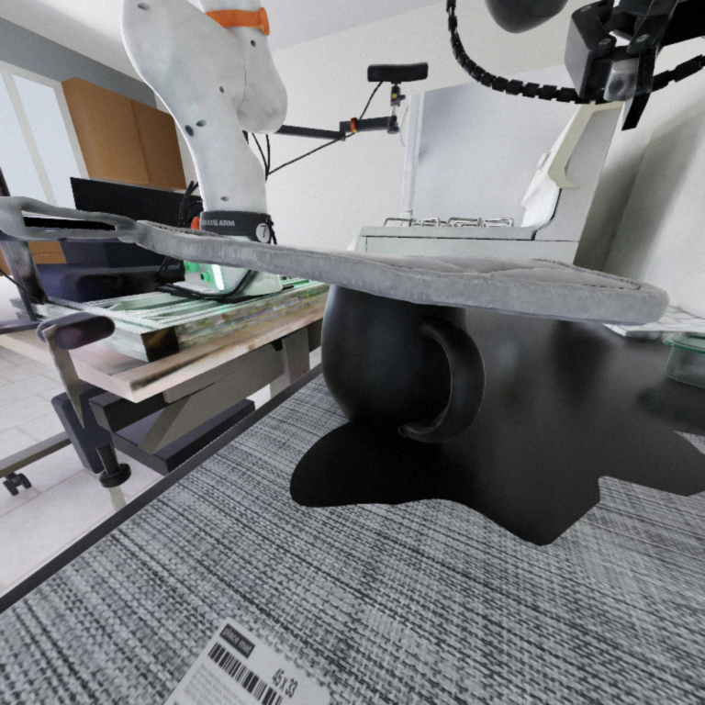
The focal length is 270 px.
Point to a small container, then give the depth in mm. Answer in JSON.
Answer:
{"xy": [680, 361], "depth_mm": 281}

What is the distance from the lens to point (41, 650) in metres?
0.093

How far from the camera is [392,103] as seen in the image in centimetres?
76.1

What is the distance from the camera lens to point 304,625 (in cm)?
10.1

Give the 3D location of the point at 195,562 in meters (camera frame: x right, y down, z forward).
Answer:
(-0.069, 0.092, 0.120)

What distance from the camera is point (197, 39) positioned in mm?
350

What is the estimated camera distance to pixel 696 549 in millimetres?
130

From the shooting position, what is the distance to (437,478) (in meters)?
0.166

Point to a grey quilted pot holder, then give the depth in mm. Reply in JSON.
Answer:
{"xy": [484, 284], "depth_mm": 78}

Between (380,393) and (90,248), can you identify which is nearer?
(380,393)

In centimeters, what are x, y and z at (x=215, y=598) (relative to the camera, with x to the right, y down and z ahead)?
(-5.4, 9.7, 10.9)

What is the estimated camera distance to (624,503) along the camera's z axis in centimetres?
15.2

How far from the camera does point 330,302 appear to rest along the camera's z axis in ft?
0.571

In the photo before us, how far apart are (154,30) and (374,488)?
54.9 centimetres

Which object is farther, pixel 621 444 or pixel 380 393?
pixel 621 444

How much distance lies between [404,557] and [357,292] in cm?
13.1

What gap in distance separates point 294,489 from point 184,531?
5.4cm

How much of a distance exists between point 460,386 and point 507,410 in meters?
0.140

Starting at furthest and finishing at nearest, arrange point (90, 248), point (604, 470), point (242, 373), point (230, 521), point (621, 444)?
point (90, 248)
point (242, 373)
point (621, 444)
point (604, 470)
point (230, 521)
